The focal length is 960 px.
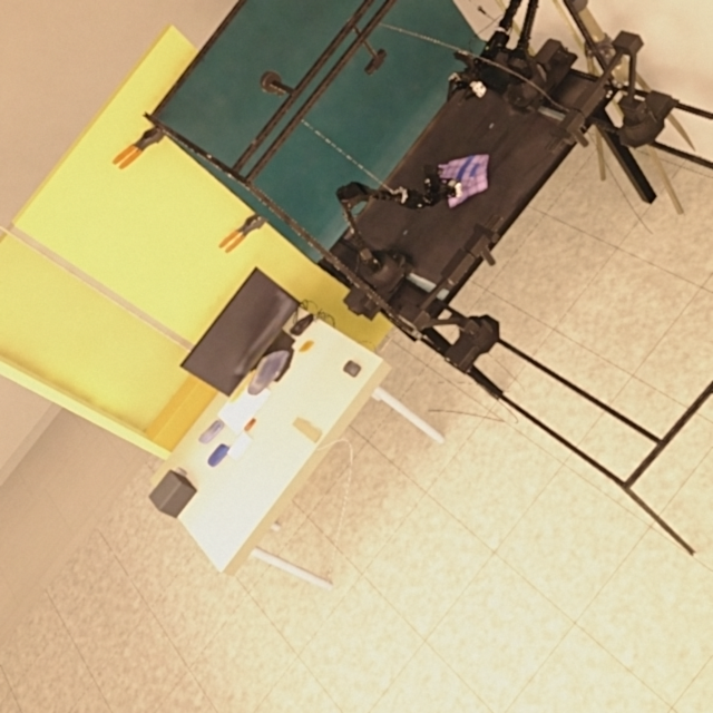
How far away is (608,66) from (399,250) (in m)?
1.092

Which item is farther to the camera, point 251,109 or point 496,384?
point 496,384

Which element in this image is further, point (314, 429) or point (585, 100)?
point (314, 429)

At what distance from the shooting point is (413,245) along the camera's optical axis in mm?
3823

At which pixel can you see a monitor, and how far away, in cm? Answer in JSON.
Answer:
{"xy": [259, 304], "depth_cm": 386.1}

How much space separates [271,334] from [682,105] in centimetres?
179.8

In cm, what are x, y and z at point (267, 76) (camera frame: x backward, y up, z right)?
(-300.5, 87.9, -27.8)

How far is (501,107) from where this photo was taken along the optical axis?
3.893 metres

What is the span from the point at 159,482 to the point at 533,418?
1616 millimetres

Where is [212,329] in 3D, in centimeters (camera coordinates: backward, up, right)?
(-377.5, 10.8, -56.8)

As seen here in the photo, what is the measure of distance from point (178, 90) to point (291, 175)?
2.014 feet

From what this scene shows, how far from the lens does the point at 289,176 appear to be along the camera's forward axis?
3845 millimetres

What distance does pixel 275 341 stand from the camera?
405.2cm

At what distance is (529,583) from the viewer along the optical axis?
369.4 cm

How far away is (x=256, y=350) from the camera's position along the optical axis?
155.93 inches

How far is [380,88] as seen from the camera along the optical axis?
3.903m

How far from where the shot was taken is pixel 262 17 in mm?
3464

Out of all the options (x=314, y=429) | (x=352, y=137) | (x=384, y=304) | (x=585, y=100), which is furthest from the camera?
(x=352, y=137)
